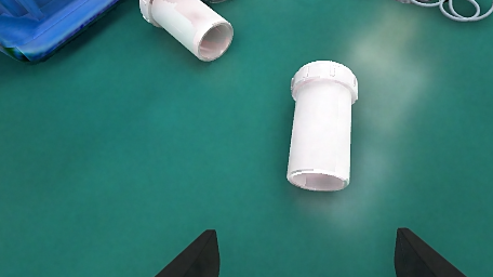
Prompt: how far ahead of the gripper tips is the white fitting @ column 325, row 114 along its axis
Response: Along where the gripper points, the separation between its tips and the white fitting @ column 325, row 114 is 4.7 centimetres.

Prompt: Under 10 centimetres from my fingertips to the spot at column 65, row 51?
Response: No

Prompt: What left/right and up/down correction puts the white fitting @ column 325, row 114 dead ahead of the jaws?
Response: Aligning the claw with the white fitting @ column 325, row 114 in the gripper's own frame takes 0.8 centimetres right and 2.2 centimetres up.

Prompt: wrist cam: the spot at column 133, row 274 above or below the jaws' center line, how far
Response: In the eye-in-hand camera, the up/down gap between the gripper's aim and the spot at column 133, row 274 is 3.1 centimetres down.

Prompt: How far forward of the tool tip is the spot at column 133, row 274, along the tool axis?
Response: The spot at column 133, row 274 lies ahead of the gripper tips, along the gripper axis, by 1.5 centimetres.

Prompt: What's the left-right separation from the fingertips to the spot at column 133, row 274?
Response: The side offset from the fingertips to the spot at column 133, row 274 works out to 6.5 centimetres left.

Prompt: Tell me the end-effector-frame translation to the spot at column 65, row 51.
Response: In the end effector's own frame, reaching the spot at column 65, row 51 takes a move of 13.7 centimetres left, 2.8 centimetres up and 11.5 centimetres forward.

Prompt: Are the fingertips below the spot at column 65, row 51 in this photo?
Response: Yes.

